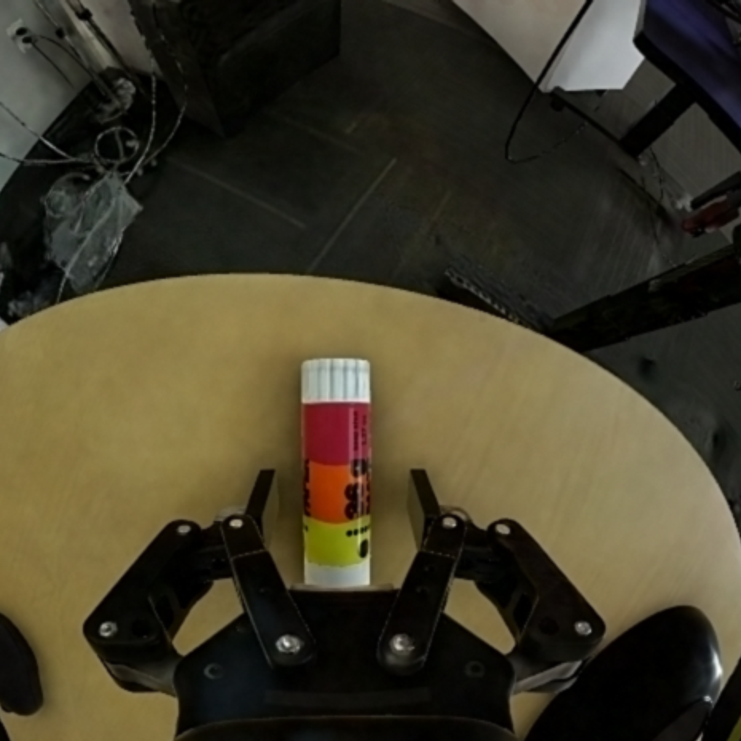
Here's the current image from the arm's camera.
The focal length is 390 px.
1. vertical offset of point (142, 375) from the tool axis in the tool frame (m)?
Move 0.046 m up.
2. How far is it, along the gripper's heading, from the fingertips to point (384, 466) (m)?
0.006 m or so.
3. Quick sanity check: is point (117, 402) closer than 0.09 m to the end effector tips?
no
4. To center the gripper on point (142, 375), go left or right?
Left, judging by the image.
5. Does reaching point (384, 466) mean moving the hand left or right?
Going by the photo, right.
